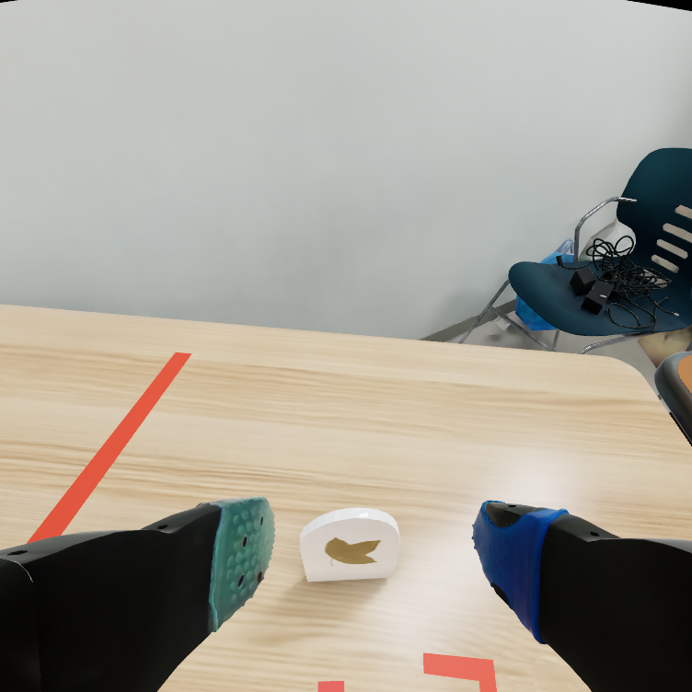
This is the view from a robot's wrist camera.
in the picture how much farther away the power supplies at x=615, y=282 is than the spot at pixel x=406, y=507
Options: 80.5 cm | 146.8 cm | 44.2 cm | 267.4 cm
80.5 cm
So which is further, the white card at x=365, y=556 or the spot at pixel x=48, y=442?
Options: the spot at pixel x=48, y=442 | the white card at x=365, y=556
the spot at pixel x=48, y=442
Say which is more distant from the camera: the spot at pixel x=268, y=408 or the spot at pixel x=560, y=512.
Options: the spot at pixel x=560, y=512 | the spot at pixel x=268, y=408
the spot at pixel x=268, y=408
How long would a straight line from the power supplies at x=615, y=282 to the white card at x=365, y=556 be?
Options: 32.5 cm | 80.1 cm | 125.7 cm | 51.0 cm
125.7 cm
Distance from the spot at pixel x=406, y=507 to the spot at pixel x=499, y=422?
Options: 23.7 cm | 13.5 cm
13.5 cm
